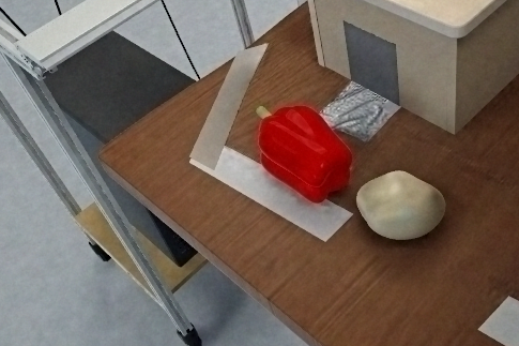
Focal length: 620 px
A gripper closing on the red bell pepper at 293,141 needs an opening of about 2.0 inches.
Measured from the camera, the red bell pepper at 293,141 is 15.4 inches away.
